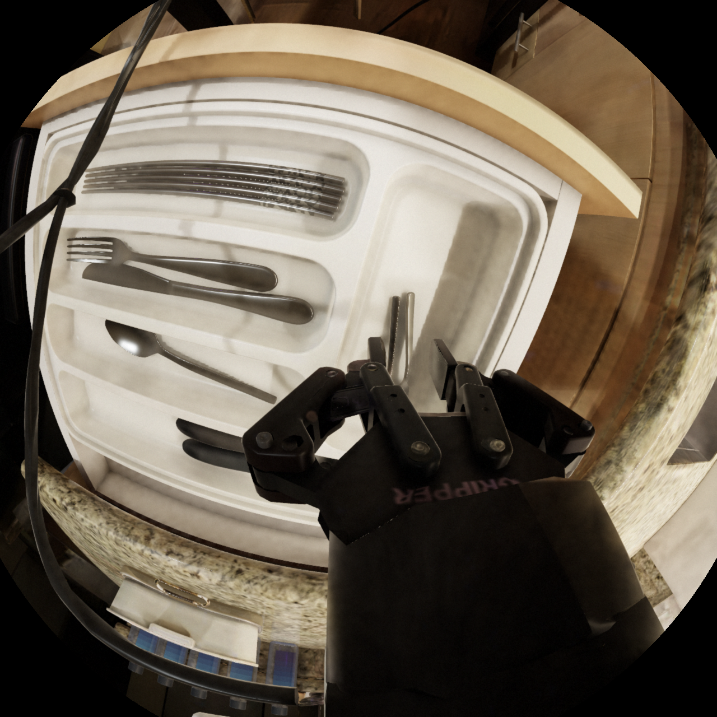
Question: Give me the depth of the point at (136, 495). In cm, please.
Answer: approx. 26.2 cm

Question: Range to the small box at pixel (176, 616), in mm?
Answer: approx. 168 mm

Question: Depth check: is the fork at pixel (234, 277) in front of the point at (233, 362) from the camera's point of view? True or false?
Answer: true

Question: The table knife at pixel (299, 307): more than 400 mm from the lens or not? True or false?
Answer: false

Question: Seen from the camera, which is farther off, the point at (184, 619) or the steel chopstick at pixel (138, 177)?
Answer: the point at (184, 619)

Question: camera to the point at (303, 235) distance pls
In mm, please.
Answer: approx. 146 mm

